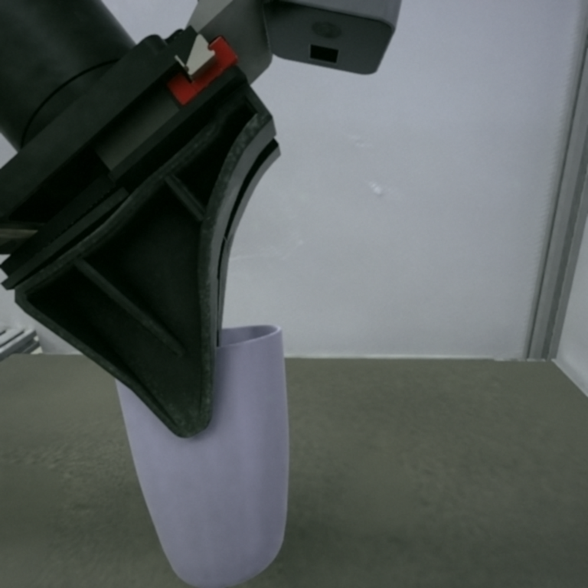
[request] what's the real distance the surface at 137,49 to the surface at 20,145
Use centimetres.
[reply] about 5.3 centimetres
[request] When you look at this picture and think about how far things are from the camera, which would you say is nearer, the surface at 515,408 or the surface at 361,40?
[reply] the surface at 361,40
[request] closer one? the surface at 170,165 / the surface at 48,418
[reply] the surface at 170,165
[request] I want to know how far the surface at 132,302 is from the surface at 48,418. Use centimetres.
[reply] about 37.4 centimetres
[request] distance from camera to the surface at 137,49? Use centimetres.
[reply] about 11.2 centimetres
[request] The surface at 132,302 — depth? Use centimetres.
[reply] about 13.9 centimetres
